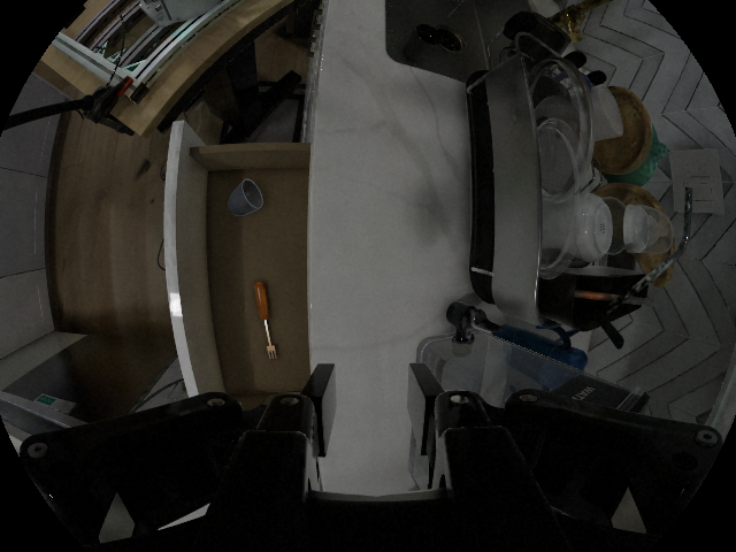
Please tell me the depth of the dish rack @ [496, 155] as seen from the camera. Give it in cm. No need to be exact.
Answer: 26 cm
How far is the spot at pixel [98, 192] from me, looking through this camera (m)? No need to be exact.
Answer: 0.82 m
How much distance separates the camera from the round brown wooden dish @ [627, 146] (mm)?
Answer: 236 mm
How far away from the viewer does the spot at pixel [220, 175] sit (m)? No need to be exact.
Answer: 0.41 m
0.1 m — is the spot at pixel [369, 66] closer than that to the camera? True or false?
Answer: false
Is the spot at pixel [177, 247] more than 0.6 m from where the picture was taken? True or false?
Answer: false
